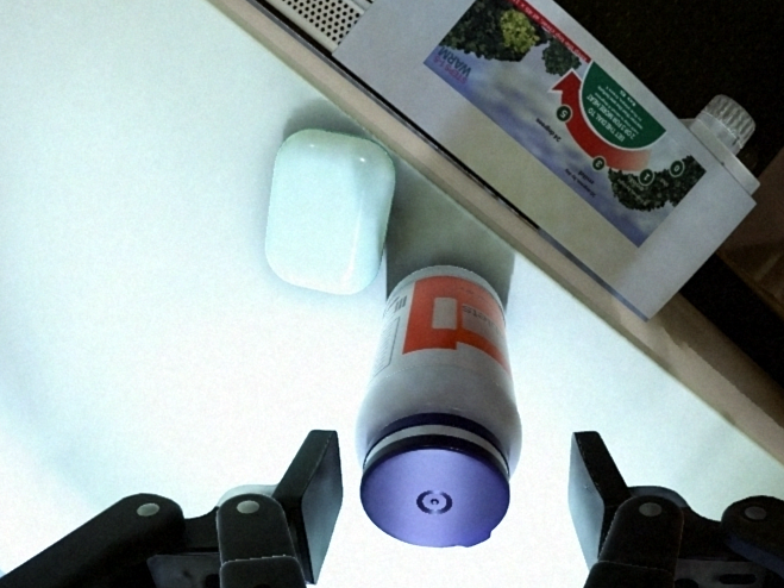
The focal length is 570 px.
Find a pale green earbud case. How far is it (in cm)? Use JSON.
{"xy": [342, 202], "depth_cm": 19.6}
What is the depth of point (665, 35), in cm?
94.0
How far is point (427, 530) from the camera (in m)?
0.133
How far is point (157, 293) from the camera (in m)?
0.229
